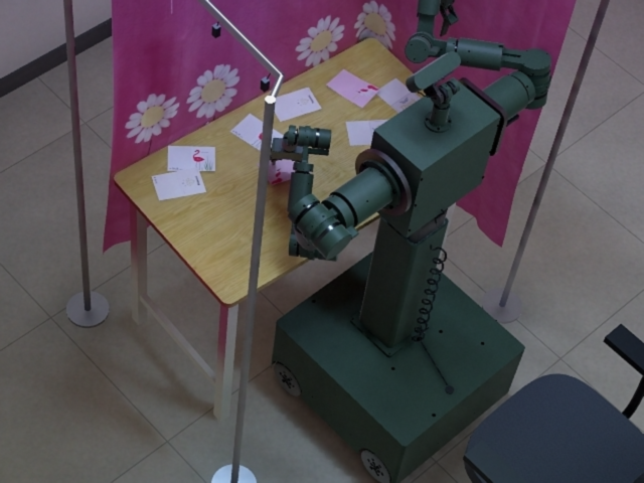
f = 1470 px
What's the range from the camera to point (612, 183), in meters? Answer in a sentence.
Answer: From where the picture was taken, point (612, 183) is about 5.41m away.
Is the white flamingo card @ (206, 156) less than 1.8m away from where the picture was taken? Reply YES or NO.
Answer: NO
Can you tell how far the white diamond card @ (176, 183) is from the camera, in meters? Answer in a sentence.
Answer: The camera is separated from the white diamond card @ (176, 183) by 4.28m.
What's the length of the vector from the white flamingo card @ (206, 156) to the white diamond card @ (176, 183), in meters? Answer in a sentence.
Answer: The vector from the white flamingo card @ (206, 156) to the white diamond card @ (176, 183) has a length of 0.14m.
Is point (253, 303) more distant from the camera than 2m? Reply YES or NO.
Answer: YES
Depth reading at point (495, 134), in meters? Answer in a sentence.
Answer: The camera sees point (495, 134) at a depth of 3.90m.
